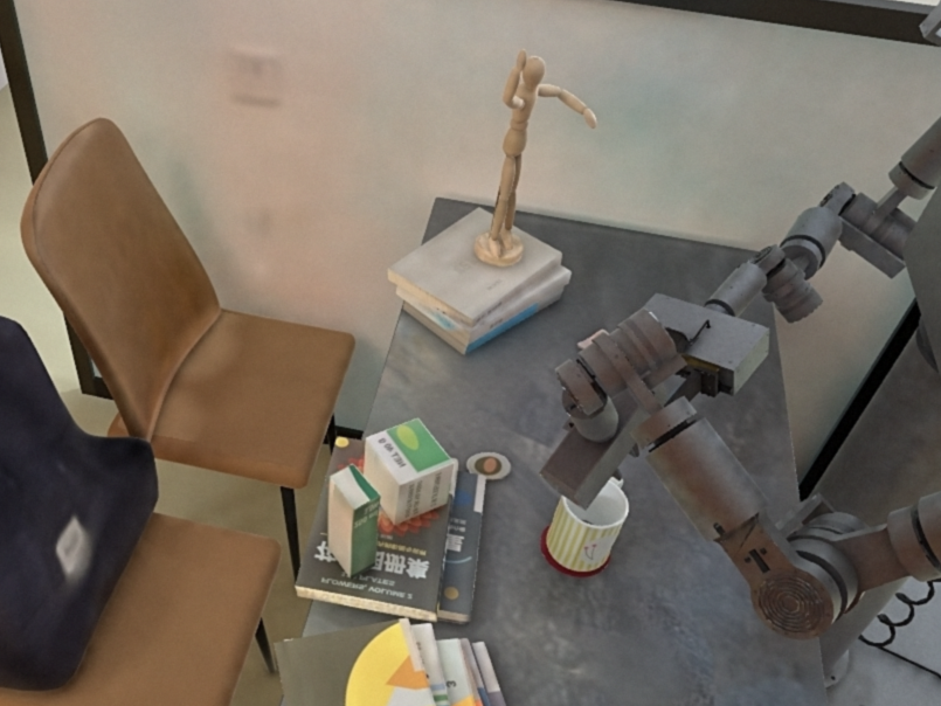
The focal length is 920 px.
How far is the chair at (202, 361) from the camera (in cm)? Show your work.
Real span ≈ 66.2 cm
Edge pixels: (24, 203), (315, 461)
Apparent span = √((315 − 24)² + (461 − 203)²) = 389 px
Distance from the camera = focal length × real span / apparent span = 920 × 66.2 / 389 = 156.6 cm
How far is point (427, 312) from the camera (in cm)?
141.0
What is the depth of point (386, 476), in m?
1.092
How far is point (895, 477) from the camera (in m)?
1.093
